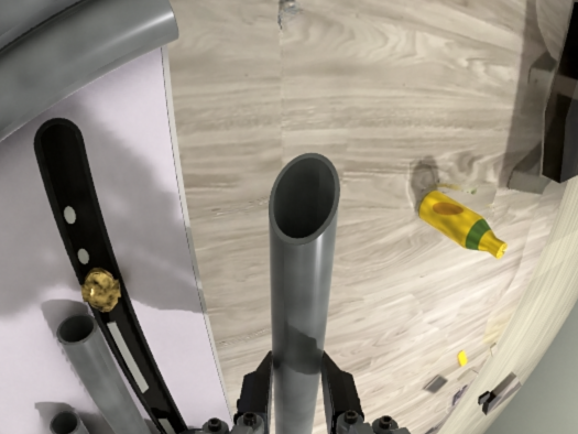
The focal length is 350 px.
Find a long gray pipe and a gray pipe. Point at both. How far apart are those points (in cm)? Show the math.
Long gray pipe: at (304, 274), depth ≈ 13.3 cm
Gray pipe: at (128, 426), depth ≈ 17.1 cm
Offset across the image ≈ 14.4 cm
Depth offset = 17.1 − 13.3 = 3.8 cm
Total distance = √(offset across the image² + depth offset²) = √(14.4² + 3.8²) = 14.9 cm
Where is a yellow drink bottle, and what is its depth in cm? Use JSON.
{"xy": [442, 214], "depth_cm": 53.9}
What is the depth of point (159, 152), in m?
0.136
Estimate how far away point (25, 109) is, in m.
0.087
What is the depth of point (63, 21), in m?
0.080
